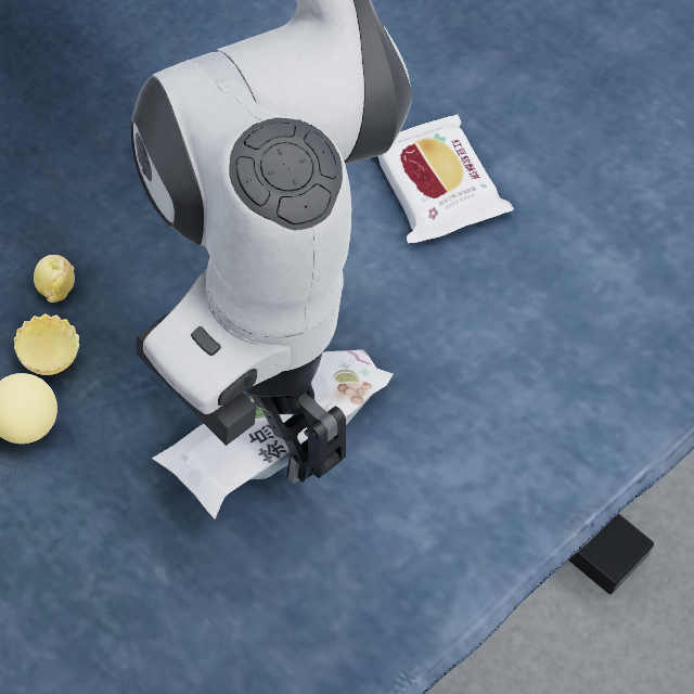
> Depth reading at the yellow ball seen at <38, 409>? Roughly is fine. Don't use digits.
six feet
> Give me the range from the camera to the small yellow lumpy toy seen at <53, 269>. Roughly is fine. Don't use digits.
six feet
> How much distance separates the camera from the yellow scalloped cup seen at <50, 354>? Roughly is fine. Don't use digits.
six feet
